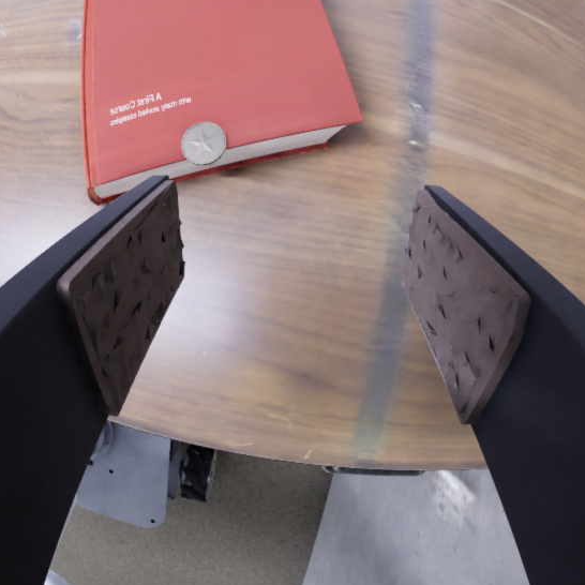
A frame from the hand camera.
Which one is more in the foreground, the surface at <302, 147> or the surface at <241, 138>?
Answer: It looks like the surface at <241, 138> is nearer.
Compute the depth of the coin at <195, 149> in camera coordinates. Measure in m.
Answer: 0.175 meters, roughly.
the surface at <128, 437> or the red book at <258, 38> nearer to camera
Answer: It looks like the red book at <258, 38> is nearer.
